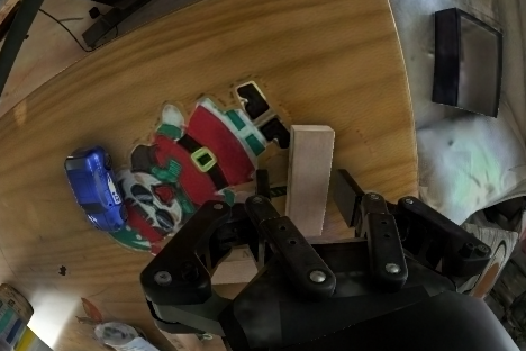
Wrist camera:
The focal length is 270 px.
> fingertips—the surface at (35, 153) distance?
21 cm
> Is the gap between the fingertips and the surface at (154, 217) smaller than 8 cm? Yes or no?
no
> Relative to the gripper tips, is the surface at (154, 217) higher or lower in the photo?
lower
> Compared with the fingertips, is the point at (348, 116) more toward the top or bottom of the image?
top
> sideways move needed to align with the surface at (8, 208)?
29 cm left
